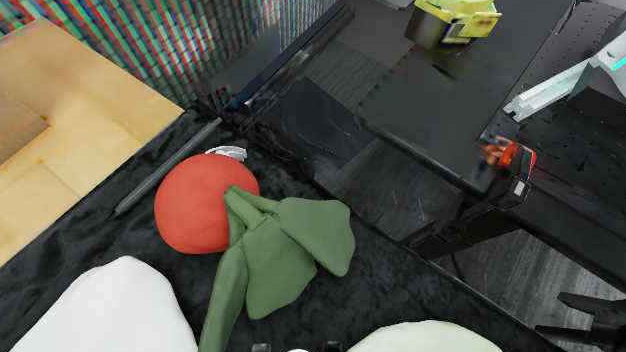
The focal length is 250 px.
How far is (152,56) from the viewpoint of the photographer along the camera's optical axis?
29.83 inches

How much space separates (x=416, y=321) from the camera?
212mm

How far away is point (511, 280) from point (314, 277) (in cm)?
125.6

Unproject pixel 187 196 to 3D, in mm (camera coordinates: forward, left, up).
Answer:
(171, 89, -14)

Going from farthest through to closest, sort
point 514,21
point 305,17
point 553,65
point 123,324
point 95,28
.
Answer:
point 305,17 > point 95,28 > point 514,21 > point 553,65 > point 123,324

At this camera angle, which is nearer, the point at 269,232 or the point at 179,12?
the point at 269,232

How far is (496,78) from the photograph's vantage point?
40.6 centimetres

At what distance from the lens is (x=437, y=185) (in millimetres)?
1288

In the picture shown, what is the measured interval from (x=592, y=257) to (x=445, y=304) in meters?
0.20

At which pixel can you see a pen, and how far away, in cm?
[146,188], 22.9 cm

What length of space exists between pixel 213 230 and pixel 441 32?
42.1 centimetres

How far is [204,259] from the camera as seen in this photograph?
21.5 cm

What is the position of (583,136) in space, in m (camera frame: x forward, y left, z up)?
(0.349, -0.339, 0.051)

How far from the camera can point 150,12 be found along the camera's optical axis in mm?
687

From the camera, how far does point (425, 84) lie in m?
0.39

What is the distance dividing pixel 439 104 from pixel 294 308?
12.93 inches

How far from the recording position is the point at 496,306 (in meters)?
0.22

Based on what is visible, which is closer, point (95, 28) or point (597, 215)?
point (597, 215)
